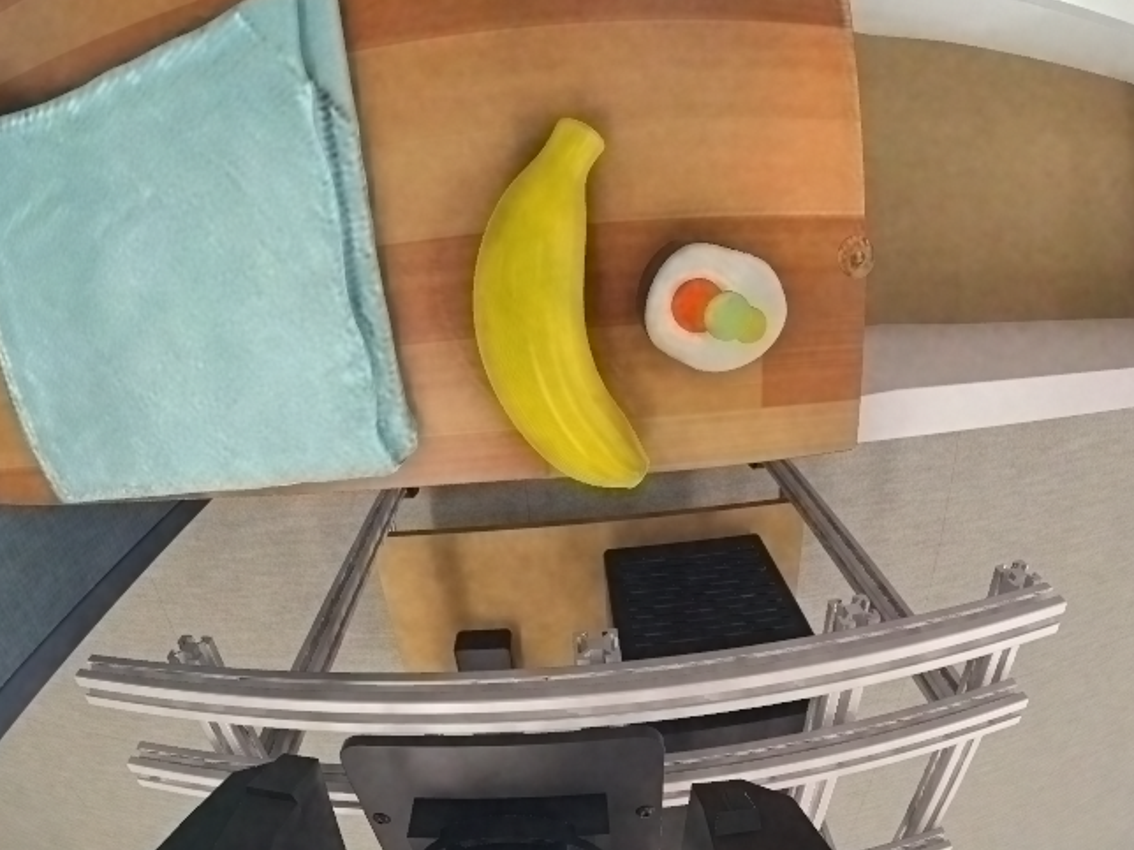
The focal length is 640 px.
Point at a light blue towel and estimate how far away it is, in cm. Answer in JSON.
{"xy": [238, 266], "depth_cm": 16.9}
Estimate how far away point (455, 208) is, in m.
0.18
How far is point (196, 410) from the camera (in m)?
0.18
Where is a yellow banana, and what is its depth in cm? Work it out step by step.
Location: (541, 296)
Opposite edges: (529, 165), (574, 478)
Size in pixels = √((574 - 529)² + (478 - 165)²) = 316 px
True size ≈ 8.4 cm
Distance = focal length · true size / size in pixels = 640 · 8.4 / 316 = 17.0 cm
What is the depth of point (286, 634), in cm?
86.9
